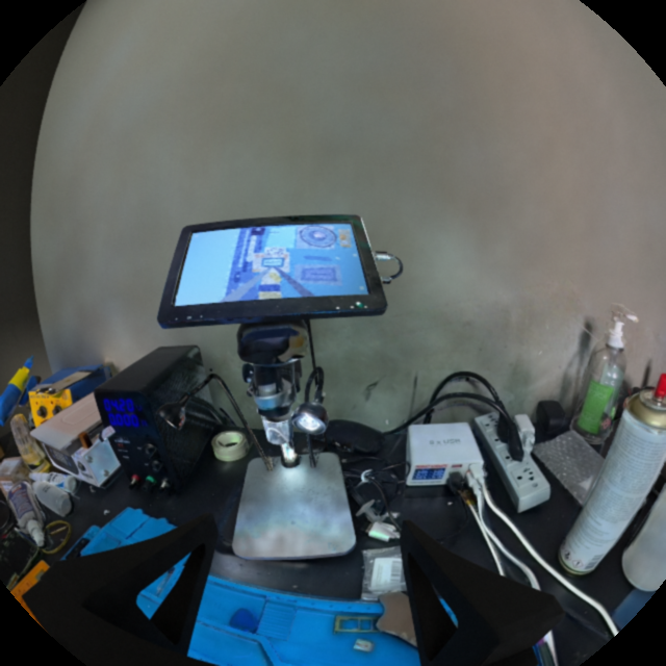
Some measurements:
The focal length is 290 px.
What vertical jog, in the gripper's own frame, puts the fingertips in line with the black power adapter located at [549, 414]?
The gripper's vertical error to the black power adapter located at [549, 414], expressed in its own frame, is 71 millimetres down.

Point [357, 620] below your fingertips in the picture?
Yes.

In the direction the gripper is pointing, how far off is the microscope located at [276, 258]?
I'd say 148 millimetres.

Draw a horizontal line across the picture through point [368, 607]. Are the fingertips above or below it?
In the picture, the fingertips are above point [368, 607].

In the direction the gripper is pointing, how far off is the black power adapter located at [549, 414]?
I'd say 232 millimetres.

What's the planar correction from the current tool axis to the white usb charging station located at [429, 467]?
It's 118 millimetres to the right and 86 millimetres down.

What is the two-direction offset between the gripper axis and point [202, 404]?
To line the gripper up with point [202, 404] in its own frame, it should move 193 millimetres to the left and 64 millimetres down.

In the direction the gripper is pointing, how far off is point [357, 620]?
I'd say 23 millimetres.

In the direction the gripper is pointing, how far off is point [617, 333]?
I'd say 156 millimetres.

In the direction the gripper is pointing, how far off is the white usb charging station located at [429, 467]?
I'd say 170 millimetres.

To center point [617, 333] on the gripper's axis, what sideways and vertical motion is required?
Aligning the claw with point [617, 333] in the gripper's own frame takes 394 millimetres to the right and 66 millimetres up.

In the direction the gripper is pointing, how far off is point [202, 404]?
I'd say 299 millimetres.

